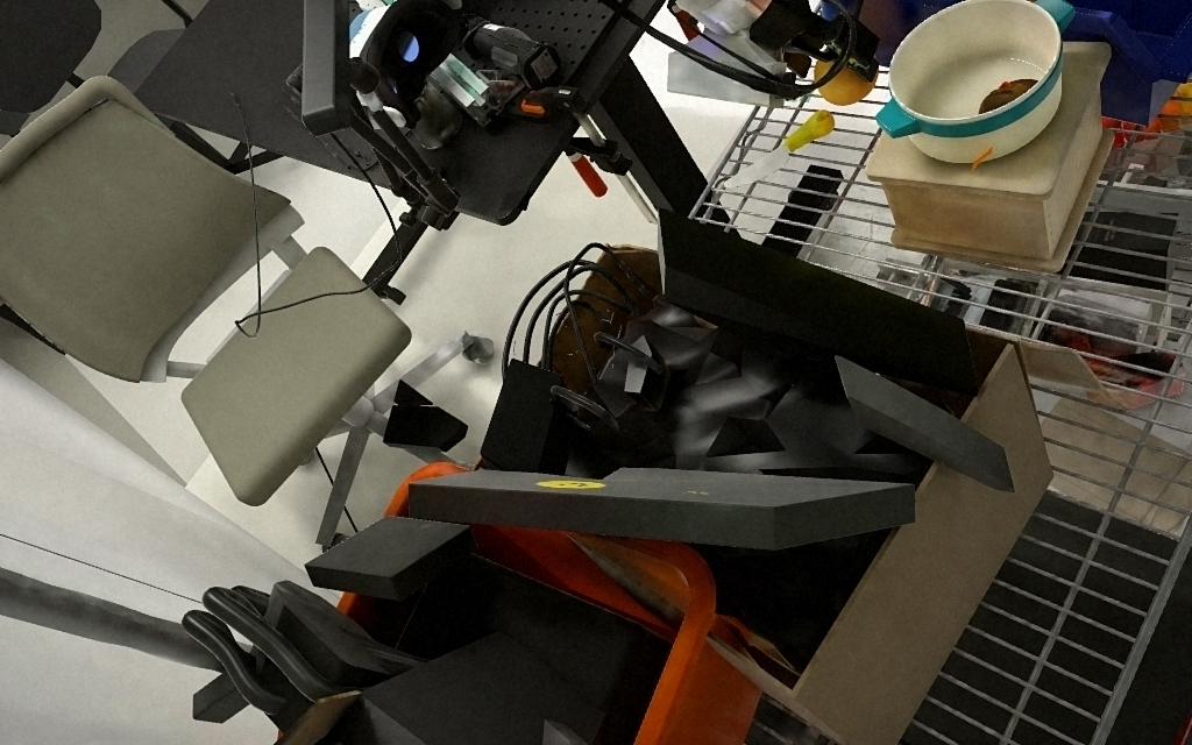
**Tell me the distance between the camera and the wooden box at pixel [1029, 182]. Reply in plain English.**
Approximately 688 millimetres.

**Can you tell how far the white pot at pixel [966, 54] is from the camera? Reply in plain English.**
The depth is 764 millimetres.

**From end to end, how long is the black box at pixel [893, 330]? Reply in plain English.**
I make the black box at pixel [893, 330] about 207 millimetres.

**What's the distance from my viewpoint to the black box at pixel [893, 330]? Reply in plain English.**
That's 544 millimetres.

